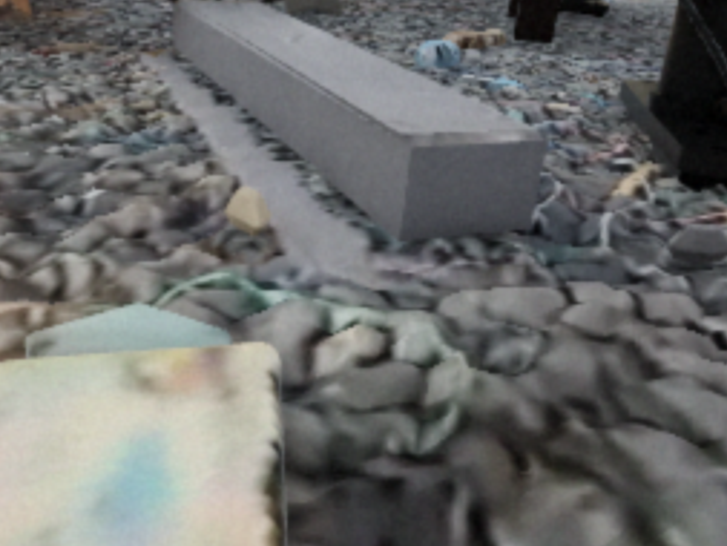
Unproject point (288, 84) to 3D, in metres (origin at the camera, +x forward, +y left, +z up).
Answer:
(0.405, 0.035, 0.084)

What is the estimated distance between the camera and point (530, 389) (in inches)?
8.30

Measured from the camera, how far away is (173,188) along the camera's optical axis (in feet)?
1.14

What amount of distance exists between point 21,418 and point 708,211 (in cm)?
30.8

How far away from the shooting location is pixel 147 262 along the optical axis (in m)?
0.27

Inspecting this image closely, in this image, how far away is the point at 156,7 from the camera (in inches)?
36.03

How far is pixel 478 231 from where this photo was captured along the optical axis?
313mm

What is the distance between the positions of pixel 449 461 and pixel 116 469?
0.08 m

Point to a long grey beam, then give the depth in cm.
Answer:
[412,122], 30.8 cm

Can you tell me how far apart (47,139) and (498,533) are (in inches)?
12.56

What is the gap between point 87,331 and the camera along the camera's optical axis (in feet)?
0.63

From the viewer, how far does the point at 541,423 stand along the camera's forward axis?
7.91 inches

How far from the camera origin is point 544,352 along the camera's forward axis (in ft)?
0.76

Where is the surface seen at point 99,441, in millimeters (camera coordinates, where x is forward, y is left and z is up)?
(135, 43, -27)
